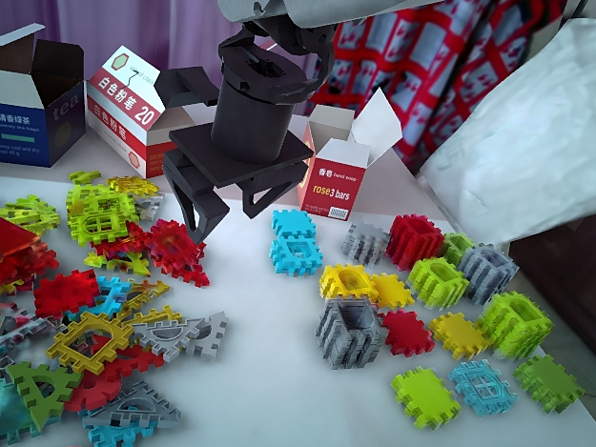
(1) I need to know: is the red carton near (326, 132) nearer the camera than the red gear tile near (99, 389) is? Return a boolean.
Solution: False
(2) I need to know: is the blue tile near (116, 434) nearer the camera than the yellow frame tile near (90, 319) is? Return a boolean.
Solution: True
(3) I need to know: is the surface at (271, 433) nearer the camera than the surface at (373, 152) is? Return a boolean.
Solution: True
(4) I need to know: is the surface at (69, 335) nearer the camera than the surface at (568, 198) is? Return a boolean.
Solution: True
(5) I need to know: is the surface at (548, 193) nearer the camera than the surface at (98, 293) is? Return a boolean.
Solution: False
